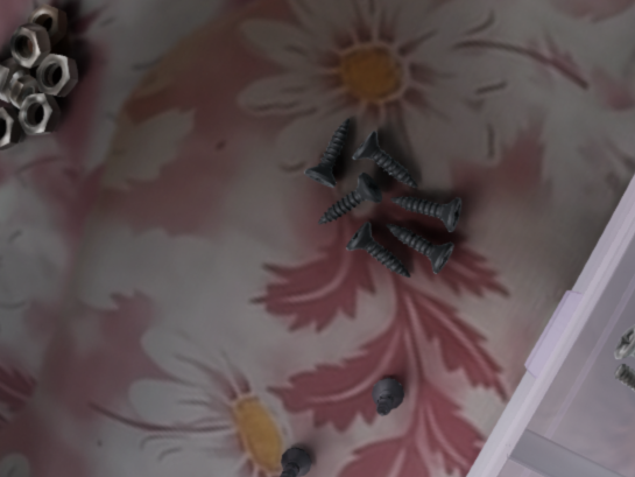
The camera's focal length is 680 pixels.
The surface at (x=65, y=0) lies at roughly 176 mm from the camera.
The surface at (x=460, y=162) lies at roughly 158 mm from the camera.
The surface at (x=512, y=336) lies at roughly 158 mm from the camera.
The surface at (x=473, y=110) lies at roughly 156 mm from the camera.
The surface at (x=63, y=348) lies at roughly 182 mm from the camera.
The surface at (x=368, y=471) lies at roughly 167 mm from the camera.
